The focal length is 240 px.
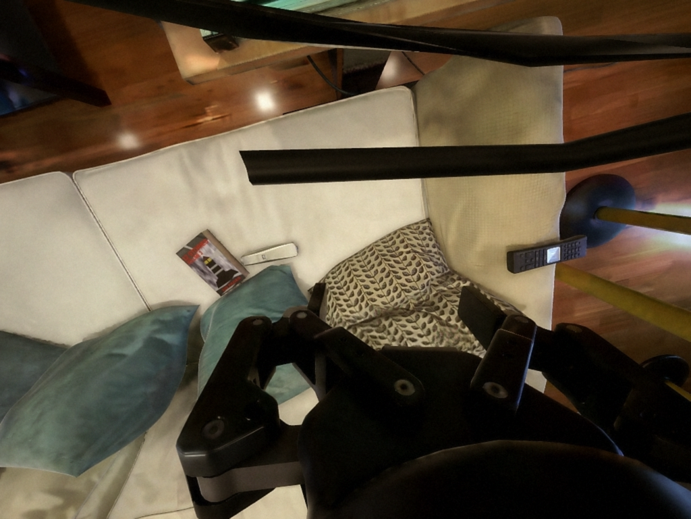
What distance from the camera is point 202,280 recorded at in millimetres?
738

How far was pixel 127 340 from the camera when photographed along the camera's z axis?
65.3 centimetres

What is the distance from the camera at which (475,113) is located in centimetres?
48.3

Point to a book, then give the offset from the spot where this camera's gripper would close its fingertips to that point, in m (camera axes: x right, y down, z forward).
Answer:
(201, 251), offset (-0.432, -0.042, 0.500)

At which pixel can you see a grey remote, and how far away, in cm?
(245, 259), 69.4 cm

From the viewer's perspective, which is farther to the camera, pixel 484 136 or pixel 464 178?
pixel 464 178

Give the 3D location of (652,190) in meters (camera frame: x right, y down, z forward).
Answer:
(1.485, -0.332, 1.164)

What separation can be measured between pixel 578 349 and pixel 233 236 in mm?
730

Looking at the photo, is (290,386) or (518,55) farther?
(290,386)

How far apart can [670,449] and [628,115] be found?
167.3 centimetres

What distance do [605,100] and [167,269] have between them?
1.830 m

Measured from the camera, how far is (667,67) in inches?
39.38

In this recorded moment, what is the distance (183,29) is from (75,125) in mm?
1153

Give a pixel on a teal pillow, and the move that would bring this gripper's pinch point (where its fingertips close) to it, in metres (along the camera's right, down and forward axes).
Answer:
(63, 403), offset (-0.680, 0.309, 0.383)

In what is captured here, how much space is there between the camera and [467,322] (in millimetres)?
144

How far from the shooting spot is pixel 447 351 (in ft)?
0.305

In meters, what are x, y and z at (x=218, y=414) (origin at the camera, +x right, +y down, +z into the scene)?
(-0.034, 0.041, 0.064)

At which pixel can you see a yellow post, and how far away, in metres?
[667, 320], 0.578 metres

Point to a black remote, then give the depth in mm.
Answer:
(538, 257), 508 mm

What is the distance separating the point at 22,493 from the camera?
61.9 cm

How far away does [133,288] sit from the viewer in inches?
29.92

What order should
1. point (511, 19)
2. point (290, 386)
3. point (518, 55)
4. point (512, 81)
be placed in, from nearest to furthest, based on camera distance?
point (518, 55) < point (512, 81) < point (290, 386) < point (511, 19)
